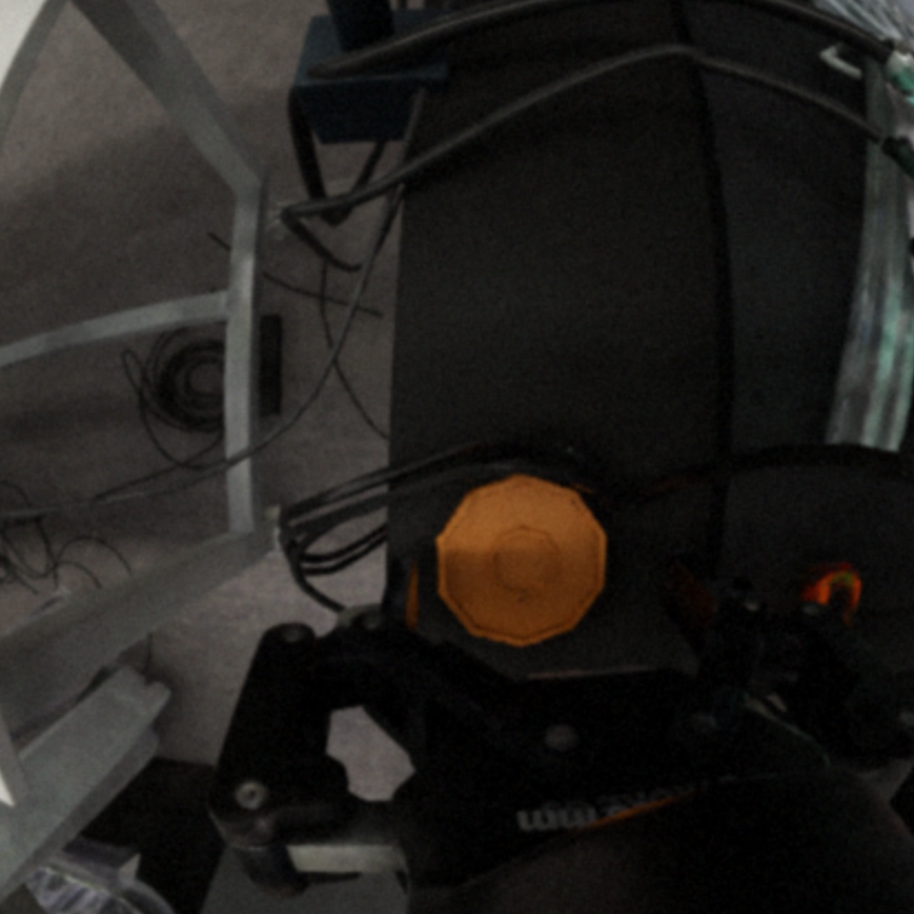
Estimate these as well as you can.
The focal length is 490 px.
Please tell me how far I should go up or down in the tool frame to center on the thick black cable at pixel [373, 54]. Up: 0.199 metres
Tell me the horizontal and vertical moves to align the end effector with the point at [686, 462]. Right: 0.060 metres, up: 0.035 metres
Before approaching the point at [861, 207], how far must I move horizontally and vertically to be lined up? Right: 0.166 metres, up: 0.165 metres
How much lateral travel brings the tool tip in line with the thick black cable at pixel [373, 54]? Left: 0.061 metres
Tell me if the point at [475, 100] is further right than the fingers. No
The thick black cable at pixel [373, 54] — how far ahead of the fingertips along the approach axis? ~0.025 metres
